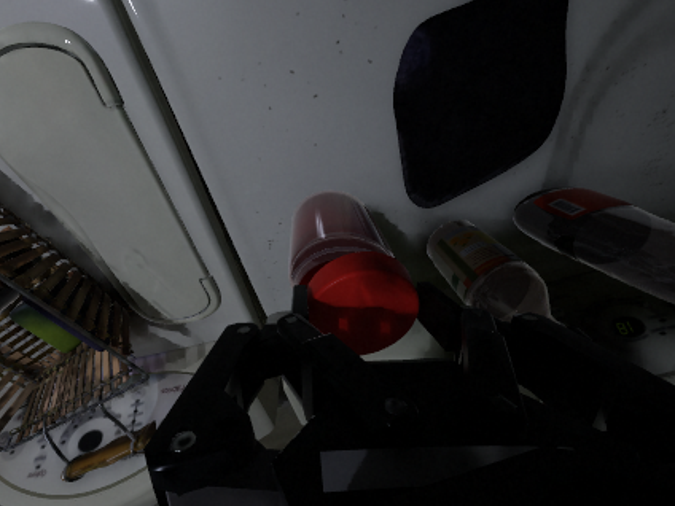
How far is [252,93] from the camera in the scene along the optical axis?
277mm

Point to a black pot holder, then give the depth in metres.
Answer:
(449,69), 0.293 metres

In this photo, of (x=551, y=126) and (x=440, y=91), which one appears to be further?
(x=551, y=126)

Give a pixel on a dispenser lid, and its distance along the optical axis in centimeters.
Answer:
[40,108], 23.9 centimeters

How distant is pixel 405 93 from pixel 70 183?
0.348 m

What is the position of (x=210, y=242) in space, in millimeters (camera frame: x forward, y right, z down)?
(337, -158, -12)

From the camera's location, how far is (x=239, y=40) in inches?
10.13

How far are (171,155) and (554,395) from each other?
0.342 metres

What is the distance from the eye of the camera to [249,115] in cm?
28.6

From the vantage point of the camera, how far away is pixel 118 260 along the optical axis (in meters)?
0.317

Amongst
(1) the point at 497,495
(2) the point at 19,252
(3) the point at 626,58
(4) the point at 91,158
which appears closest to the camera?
(1) the point at 497,495

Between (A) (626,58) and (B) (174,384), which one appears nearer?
(A) (626,58)

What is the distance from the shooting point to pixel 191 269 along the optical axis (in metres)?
0.342

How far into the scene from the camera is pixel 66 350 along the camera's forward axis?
278mm

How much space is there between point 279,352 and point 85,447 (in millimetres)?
447

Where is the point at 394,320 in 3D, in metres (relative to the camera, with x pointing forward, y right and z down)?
(0.162, 0.030, 0.038)

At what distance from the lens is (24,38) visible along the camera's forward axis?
0.715 feet

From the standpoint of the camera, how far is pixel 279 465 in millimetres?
60

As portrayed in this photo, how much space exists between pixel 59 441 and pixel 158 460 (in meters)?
0.495
